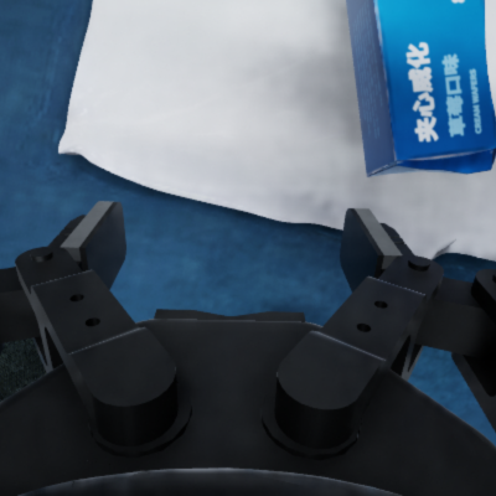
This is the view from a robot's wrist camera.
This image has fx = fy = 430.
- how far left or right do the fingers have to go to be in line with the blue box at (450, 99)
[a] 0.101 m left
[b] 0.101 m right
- [b] 0.101 m right
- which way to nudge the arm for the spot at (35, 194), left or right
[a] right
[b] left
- [b] left
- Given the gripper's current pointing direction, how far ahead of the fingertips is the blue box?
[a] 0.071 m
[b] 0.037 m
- [a] 0.071 m
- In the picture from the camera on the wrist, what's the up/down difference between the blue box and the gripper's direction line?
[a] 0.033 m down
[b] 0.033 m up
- [b] 0.033 m up
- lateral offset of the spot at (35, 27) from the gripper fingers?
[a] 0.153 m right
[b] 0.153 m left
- [b] 0.153 m left
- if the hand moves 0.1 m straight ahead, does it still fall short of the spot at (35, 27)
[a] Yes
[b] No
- [a] Yes
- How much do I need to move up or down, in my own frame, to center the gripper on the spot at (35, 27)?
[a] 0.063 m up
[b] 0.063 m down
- [a] 0.063 m up
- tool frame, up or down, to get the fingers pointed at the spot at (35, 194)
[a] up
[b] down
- [b] down
